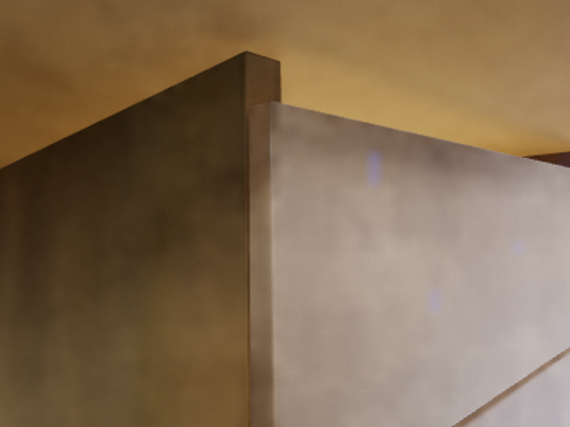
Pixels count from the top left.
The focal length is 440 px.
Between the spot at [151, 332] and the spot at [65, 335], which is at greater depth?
spot at [65, 335]
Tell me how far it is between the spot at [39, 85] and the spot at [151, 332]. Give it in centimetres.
12.4
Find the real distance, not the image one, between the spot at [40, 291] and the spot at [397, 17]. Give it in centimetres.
33.4
